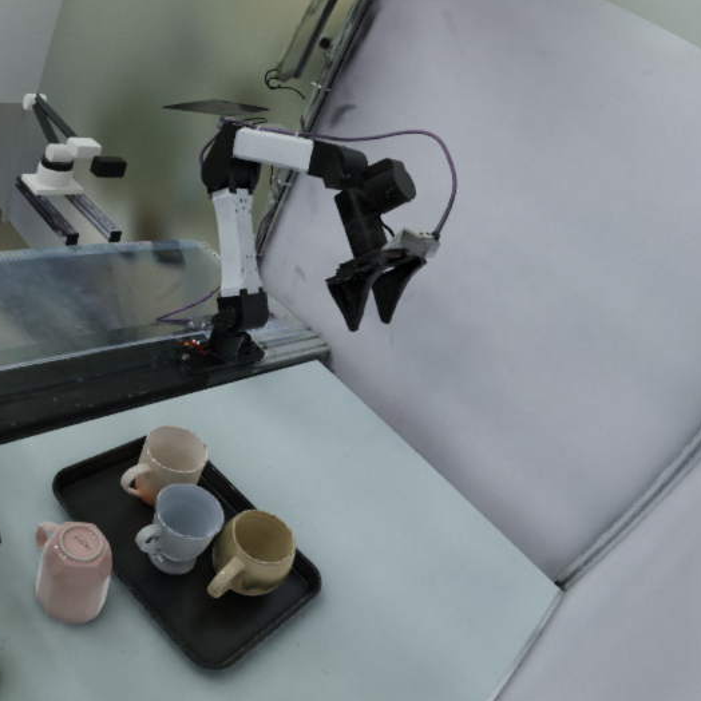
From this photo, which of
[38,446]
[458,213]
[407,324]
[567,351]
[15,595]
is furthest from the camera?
[407,324]

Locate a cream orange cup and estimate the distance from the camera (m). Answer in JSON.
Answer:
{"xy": [187, 450], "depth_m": 0.777}

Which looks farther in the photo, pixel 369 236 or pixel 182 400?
pixel 182 400

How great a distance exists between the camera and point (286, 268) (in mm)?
1371

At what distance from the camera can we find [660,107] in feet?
2.713

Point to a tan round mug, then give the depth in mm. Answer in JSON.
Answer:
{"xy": [254, 550], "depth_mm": 743}

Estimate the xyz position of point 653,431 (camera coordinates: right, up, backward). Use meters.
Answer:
(0.543, -0.135, -0.921)

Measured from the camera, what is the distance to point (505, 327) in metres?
1.070

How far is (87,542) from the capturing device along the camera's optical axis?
1.738 ft

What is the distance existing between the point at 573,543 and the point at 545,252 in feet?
1.835

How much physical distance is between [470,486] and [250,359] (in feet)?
1.715

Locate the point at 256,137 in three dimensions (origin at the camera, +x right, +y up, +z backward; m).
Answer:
(-0.154, 0.366, -0.925)

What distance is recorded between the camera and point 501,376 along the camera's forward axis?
1.089m

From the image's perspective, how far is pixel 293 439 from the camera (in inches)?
39.51

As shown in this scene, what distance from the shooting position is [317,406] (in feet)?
3.676

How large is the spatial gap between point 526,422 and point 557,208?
403 mm

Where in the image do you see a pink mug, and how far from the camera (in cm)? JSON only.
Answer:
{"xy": [67, 598], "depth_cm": 51.4}

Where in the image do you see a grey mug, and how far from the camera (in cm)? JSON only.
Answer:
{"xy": [190, 507], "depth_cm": 69.0}

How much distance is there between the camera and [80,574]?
50.5cm

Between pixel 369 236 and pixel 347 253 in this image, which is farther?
pixel 347 253

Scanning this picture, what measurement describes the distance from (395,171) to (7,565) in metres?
0.731
